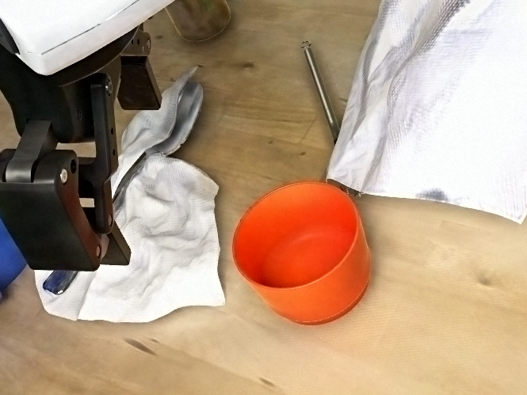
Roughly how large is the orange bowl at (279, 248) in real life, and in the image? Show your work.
Actual size ≈ 8.3 cm
Edge pixels: (264, 196), (353, 307)
Size in the image = √((353 - 264)² + (307 - 196)²) = 142 px
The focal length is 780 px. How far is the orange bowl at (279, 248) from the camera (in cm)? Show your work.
Depth = focal length · actual size / size in the image = 780 · 8.3 / 142 = 45.6 cm
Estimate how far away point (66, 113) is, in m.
0.290
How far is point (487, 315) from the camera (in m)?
0.423
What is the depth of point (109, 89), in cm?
31.5
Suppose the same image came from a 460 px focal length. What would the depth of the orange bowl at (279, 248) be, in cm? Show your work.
Depth = focal length · actual size / size in the image = 460 · 8.3 / 142 = 26.9 cm
